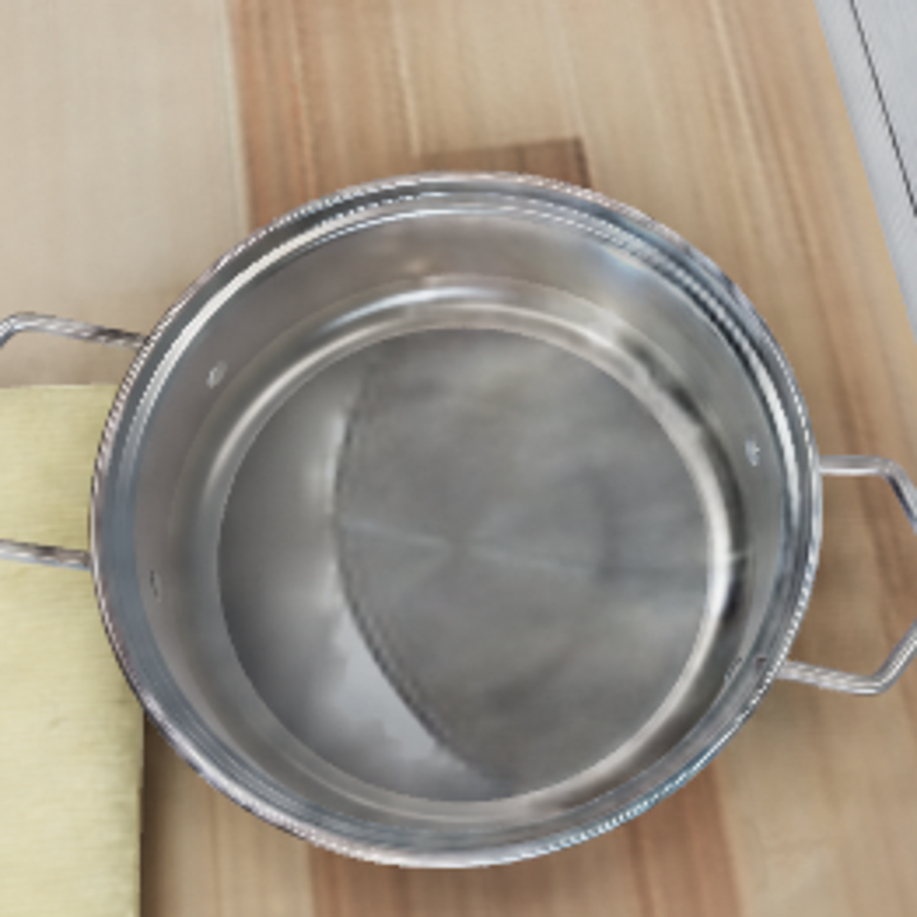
- how wide is the silver metal pot, more than 4.8 cm?
- yes
- Compute the depth of the silver metal pot in camera coordinates. A rough figure will do.
- about 22 cm
